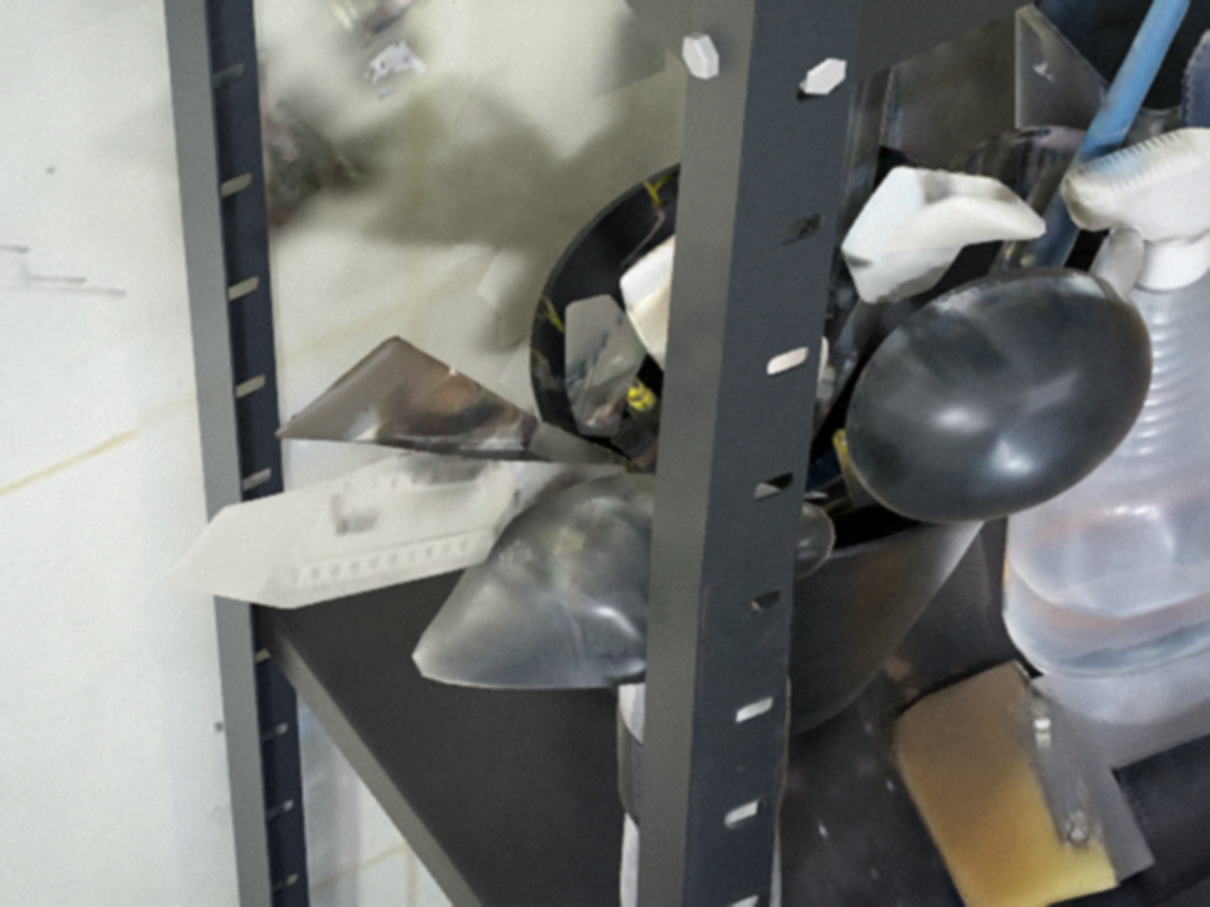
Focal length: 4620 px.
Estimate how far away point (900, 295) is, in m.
1.367
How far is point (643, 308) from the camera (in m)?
1.295
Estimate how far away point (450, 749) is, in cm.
154.1
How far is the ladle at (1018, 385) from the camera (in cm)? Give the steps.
True span ≈ 9.7 cm
Endpoints: (853, 468), (1145, 322)
Span in the image = sqrt((1145 - 853)^2 + (468 - 322)^2) = 326 px
Depth = focal length * true span / span in the image = 4620 * 9.7 / 326 = 137.5 cm
